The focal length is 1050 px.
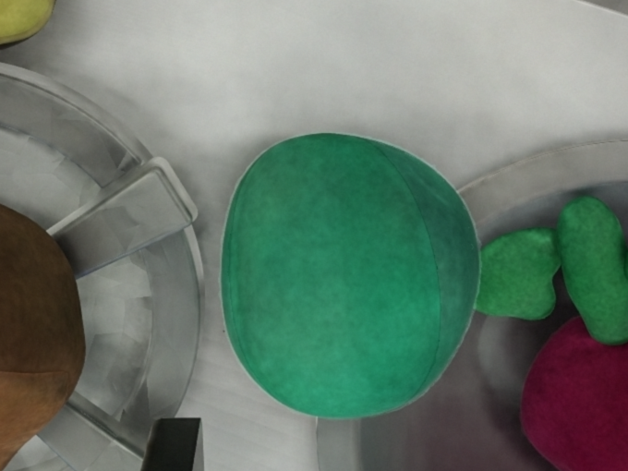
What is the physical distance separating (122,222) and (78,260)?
15mm

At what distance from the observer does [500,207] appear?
0.924 feet

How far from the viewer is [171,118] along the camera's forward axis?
0.275 meters

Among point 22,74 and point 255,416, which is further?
point 255,416

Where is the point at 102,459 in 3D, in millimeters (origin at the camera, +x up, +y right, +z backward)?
(-58, -54, -271)

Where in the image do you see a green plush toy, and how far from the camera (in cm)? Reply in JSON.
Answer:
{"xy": [307, 310], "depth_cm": 23.2}

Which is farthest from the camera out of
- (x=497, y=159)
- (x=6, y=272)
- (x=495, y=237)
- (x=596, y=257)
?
(x=495, y=237)

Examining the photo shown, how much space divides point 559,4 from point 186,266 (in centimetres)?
11.7

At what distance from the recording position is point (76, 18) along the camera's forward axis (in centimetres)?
26.6

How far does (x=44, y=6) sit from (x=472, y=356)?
0.195 meters

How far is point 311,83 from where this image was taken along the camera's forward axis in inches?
10.79

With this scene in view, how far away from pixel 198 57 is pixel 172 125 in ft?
0.062

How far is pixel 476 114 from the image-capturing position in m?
0.278

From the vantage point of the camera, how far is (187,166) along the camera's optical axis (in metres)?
0.278

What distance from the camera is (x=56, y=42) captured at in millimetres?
268

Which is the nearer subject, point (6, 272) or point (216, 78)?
point (6, 272)

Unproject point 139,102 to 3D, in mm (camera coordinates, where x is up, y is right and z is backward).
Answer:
(35, -45, -273)

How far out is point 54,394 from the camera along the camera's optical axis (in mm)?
231
